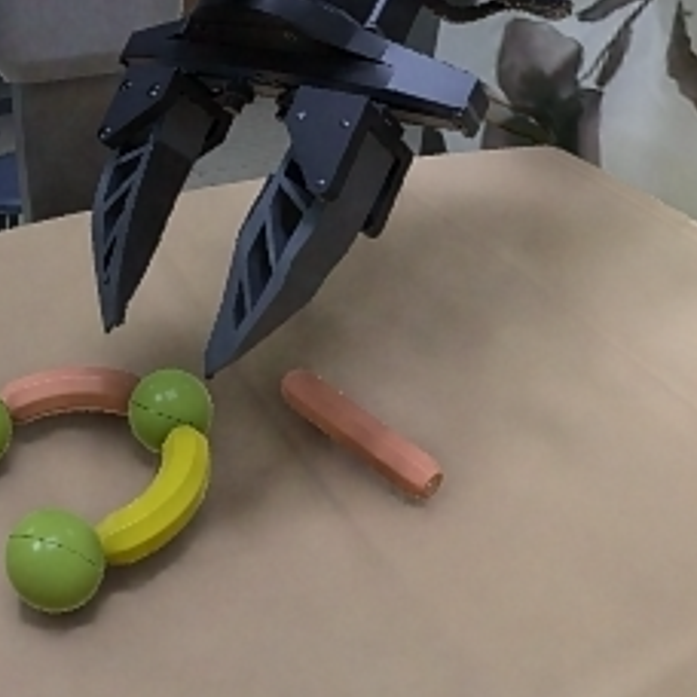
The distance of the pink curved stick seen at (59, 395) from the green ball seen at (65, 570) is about 10.1 centimetres.
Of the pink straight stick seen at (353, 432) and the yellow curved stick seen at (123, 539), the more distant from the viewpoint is the pink straight stick.
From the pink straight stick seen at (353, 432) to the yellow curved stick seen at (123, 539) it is 10.6 centimetres.
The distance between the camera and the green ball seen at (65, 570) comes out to 20.9 centimetres.
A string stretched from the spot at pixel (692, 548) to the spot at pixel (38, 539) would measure 24.8 centimetres.
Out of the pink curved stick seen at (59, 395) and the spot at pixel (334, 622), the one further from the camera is the pink curved stick seen at (59, 395).
